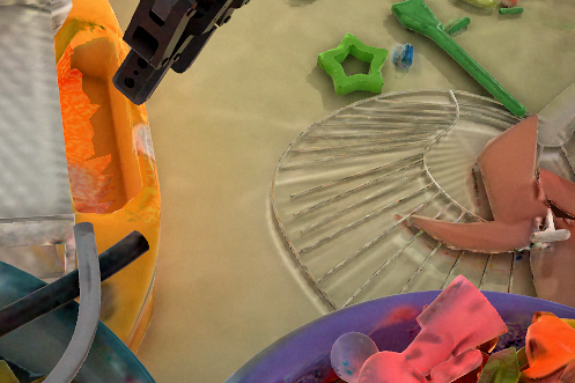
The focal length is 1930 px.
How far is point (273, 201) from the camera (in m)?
1.232
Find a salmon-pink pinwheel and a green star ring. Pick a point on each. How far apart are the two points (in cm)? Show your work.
Salmon-pink pinwheel: pixel (548, 257), depth ≈ 120.8 cm
Green star ring: pixel (377, 57), depth ≈ 129.9 cm
Offset in the image plane ≈ 16.1 cm
Depth offset = 129.9 − 120.8 = 9.1 cm
Straight-line distance = √(offset in the image plane² + depth offset²) = √(16.1² + 9.1²) = 18.5 cm
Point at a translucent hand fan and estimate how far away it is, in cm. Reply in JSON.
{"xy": [433, 182], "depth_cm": 125.0}
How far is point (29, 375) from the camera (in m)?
1.064
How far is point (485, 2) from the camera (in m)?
1.342
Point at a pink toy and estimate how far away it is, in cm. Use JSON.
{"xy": [443, 359], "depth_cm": 99.2}
